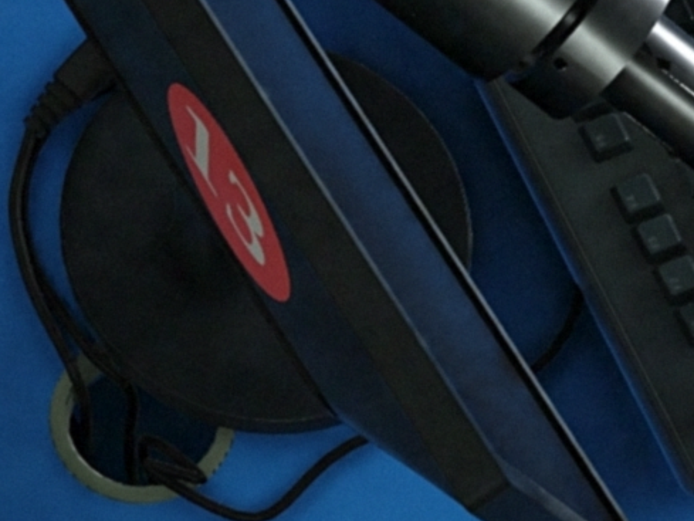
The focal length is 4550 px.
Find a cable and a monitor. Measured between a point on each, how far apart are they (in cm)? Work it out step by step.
Cable: pixel (159, 473), depth ≈ 173.7 cm
Monitor: pixel (215, 253), depth ≈ 172.6 cm
Offset across the image ≈ 8.7 cm
Depth offset = 173.7 − 172.6 = 1.1 cm
Total distance = √(offset across the image² + depth offset²) = √(8.7² + 1.1²) = 8.8 cm
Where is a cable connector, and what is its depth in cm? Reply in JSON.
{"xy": [92, 75], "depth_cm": 178.5}
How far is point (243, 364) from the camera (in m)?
1.749
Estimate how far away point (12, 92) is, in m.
1.802
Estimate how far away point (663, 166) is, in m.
1.792
